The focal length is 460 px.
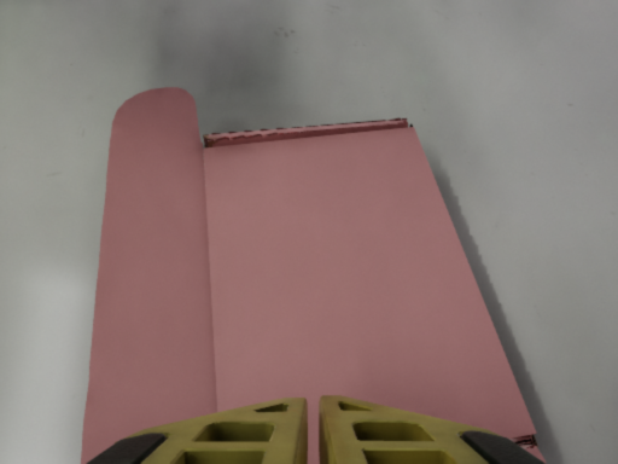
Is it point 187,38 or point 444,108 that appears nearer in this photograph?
point 444,108

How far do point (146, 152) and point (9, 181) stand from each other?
10.5 centimetres

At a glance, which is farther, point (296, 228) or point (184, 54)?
point (184, 54)

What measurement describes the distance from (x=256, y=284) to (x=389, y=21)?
25.7 cm

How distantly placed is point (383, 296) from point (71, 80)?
24.7 centimetres

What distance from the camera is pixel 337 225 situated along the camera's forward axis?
189mm

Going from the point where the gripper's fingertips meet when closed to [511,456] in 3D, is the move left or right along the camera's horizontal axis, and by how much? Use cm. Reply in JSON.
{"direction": "right", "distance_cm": 2.3}

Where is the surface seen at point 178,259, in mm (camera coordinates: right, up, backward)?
(-49, -10, -174)

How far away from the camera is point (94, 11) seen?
334mm

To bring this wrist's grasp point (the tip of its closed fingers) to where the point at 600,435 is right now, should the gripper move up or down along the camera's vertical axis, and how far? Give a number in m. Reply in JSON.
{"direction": "down", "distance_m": 0.043}

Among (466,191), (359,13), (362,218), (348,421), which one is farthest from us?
(359,13)

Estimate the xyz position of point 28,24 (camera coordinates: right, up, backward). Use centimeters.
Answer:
(-19.7, 14.5, -32.2)

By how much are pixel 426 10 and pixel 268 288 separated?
0.925ft

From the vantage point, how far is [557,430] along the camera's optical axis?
18.8 cm

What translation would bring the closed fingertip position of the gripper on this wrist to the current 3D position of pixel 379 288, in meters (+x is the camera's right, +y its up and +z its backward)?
(0.025, 0.018, -0.077)

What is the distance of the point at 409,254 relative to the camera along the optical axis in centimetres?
18.3

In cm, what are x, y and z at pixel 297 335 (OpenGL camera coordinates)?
(-0.4, -3.6, -16.2)

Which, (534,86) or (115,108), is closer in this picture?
(115,108)

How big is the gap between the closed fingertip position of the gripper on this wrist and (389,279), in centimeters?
8.7

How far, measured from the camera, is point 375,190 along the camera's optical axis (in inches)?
7.86

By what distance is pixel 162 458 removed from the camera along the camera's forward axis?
57mm

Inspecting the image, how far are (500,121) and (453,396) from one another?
0.196 meters

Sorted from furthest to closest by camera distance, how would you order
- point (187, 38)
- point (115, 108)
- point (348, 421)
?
point (187, 38)
point (115, 108)
point (348, 421)

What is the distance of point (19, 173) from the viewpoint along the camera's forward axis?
25.0 centimetres

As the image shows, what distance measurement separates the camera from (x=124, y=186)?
18.3 cm

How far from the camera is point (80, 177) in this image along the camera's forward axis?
0.250 metres

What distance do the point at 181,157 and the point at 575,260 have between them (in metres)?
0.199
